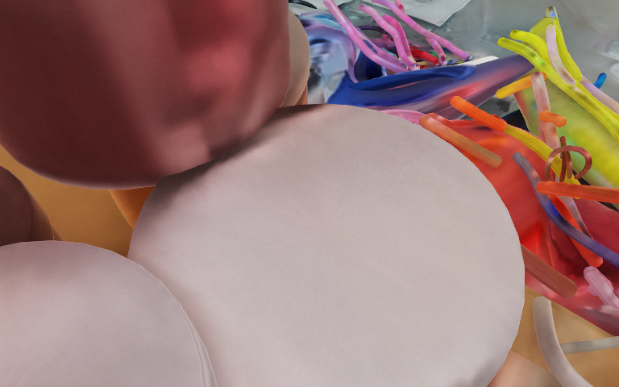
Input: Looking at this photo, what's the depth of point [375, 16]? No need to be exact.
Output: 17 inches
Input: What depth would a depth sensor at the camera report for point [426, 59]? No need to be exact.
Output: 16 inches
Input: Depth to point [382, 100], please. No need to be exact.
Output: 13 inches
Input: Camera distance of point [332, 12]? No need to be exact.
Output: 13 inches
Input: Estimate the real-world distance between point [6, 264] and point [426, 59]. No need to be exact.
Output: 15 inches
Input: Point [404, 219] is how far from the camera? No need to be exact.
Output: 3 inches
